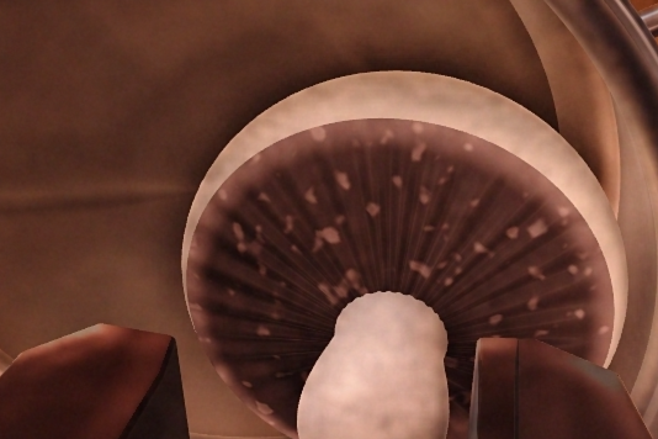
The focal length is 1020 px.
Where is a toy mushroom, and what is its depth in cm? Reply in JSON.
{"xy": [362, 290], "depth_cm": 9.7}
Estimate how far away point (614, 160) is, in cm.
11.2
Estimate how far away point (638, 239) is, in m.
0.10
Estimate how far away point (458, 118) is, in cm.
9.1
